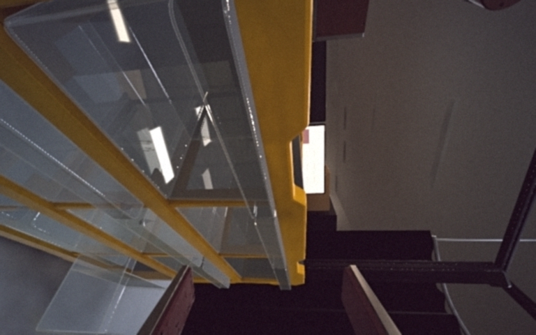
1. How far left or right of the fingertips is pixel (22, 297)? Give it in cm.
27.4 cm to the left
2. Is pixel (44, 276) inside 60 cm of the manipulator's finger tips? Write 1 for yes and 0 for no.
1
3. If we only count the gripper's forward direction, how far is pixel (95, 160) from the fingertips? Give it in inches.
0.2 in
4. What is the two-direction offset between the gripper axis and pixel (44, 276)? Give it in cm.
27.2 cm to the left, then 9.5 cm down
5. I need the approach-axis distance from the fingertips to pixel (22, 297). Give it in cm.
9.9 cm
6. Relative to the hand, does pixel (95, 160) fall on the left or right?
left
